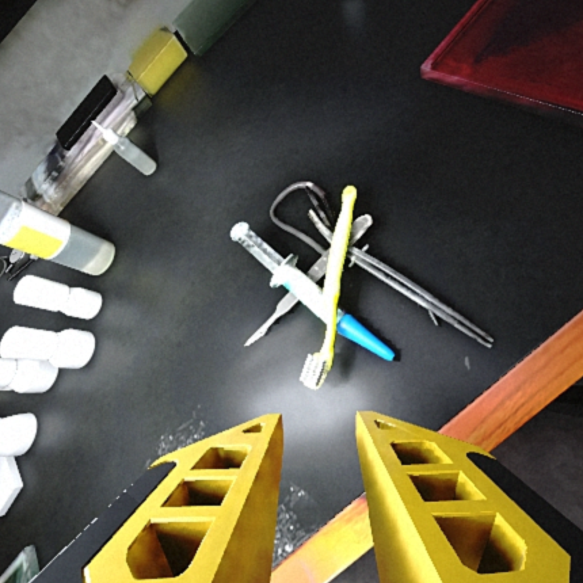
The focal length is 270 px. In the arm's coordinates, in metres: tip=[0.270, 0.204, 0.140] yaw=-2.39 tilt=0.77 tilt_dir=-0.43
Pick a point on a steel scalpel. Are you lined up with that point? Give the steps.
Steel scalpel: at (290, 303)
Spot straight below the gripper: (367, 406)
Gap right in the picture ≈ -0.052 m
Gap up in the picture ≈ 0.077 m
Picture right, in the arm's axes = (cos(yaw), sin(yaw)) = (cos(-2.39), sin(-2.39)) = (-0.731, -0.683)
Picture up, in the arm's axes = (-sin(yaw), cos(yaw)) = (0.683, -0.731)
Move = gap right × picture right + gap up × picture up = -0.052 × (-0.731, -0.683) + 0.077 × (0.683, -0.731) = (0.091, -0.021) m
New position = tip + move = (0.270, 0.204) + (0.091, -0.021) = (0.361, 0.183) m
Length of the move = √(0.091² + (-0.021)²) = 0.093 m
Lined up (within 0.02 m)? 0.093 ≥ 0.02, so no
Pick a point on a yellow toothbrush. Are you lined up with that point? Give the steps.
Yellow toothbrush: at (320, 365)
Spot straight below the gripper: (367, 406)
Gap right in the picture ≈ -0.020 m
Gap up in the picture ≈ 0.026 m
Picture right, in the arm's axes = (cos(yaw), sin(yaw)) = (cos(-2.39), sin(-2.39)) = (-0.731, -0.683)
Picture up, in the arm's axes = (-sin(yaw), cos(yaw)) = (0.683, -0.731)
Move = gap right × picture right + gap up × picture up = -0.020 × (-0.731, -0.683) + 0.026 × (0.683, -0.731) = (0.032, -0.005) m
New position = tip + move = (0.270, 0.204) + (0.032, -0.005) = (0.302, 0.199) m
Length of the move = √(0.032² + (-0.005)²) = 0.032 m
Lined up (within 0.02 m)? 0.032 ≥ 0.02, so no
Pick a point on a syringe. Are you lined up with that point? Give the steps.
Syringe: at (300, 279)
Spot straight below the gripper: (367, 406)
Gap right in the picture ≈ -0.037 m
Gap up in the picture ≈ 0.088 m
Picture right, in the arm's axes = (cos(yaw), sin(yaw)) = (cos(-2.39), sin(-2.39)) = (-0.731, -0.683)
Picture up, in the arm's axes = (-sin(yaw), cos(yaw)) = (0.683, -0.731)
Move = gap right × picture right + gap up × picture up = -0.037 × (-0.731, -0.683) + 0.088 × (0.683, -0.731) = (0.087, -0.039) m
New position = tip + move = (0.270, 0.204) + (0.087, -0.039) = (0.357, 0.165) m
Length of the move = √(0.087² + (-0.039)²) = 0.095 m
Lined up (within 0.02 m)? 0.095 ≥ 0.02, so no
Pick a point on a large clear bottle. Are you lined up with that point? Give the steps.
Large clear bottle: at (23, 225)
Spot straight below the gripper: (367, 406)
Gap right in the picture ≈ -0.290 m
Gap up in the picture ≈ 0.167 m
Picture right, in the arm's axes = (cos(yaw), sin(yaw)) = (cos(-2.39), sin(-2.39)) = (-0.731, -0.683)
Picture up, in the arm's axes = (-sin(yaw), cos(yaw)) = (0.683, -0.731)
Move = gap right × picture right + gap up × picture up = -0.290 × (-0.731, -0.683) + 0.167 × (0.683, -0.731) = (0.326, 0.076) m
New position = tip + move = (0.270, 0.204) + (0.326, 0.076) = (0.596, 0.280) m
Length of the move = √(0.326² + 0.076²) = 0.335 m
Lined up (within 0.02 m)? 0.335 ≥ 0.02, so no
